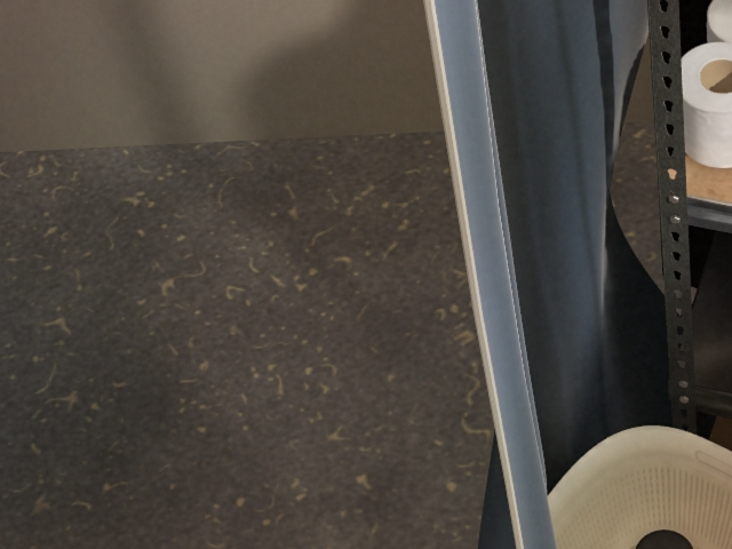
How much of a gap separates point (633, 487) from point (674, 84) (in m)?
0.680

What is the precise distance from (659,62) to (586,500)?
0.691m

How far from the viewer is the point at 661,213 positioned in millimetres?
2277

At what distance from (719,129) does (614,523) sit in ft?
2.044

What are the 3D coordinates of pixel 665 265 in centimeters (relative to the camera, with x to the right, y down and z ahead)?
(35.6, -1.0, 235.9)

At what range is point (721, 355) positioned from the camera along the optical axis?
2590 mm

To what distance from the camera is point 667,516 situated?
8.540 feet

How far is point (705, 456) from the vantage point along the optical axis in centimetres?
250.7

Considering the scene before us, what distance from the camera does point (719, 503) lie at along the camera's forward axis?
99.85 inches

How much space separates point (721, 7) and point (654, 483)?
25.56 inches

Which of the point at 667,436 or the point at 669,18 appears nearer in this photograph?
the point at 669,18

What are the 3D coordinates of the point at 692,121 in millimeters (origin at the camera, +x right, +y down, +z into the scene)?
(366, -171, 2218)

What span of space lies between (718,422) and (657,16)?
1.150 metres

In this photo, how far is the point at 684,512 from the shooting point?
2.588m

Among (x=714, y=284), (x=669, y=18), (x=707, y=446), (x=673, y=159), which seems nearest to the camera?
(x=669, y=18)

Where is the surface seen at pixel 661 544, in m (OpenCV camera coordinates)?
(0.388, 0.355, 2.601)

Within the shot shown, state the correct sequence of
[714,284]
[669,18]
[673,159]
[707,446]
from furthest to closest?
1. [714,284]
2. [707,446]
3. [673,159]
4. [669,18]

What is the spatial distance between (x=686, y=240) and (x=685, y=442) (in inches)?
12.70

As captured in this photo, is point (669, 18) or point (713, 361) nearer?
point (669, 18)

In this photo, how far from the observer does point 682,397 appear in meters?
2.581

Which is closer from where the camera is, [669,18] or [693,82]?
[669,18]

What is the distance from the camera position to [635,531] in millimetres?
2615

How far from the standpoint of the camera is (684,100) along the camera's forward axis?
2203 mm
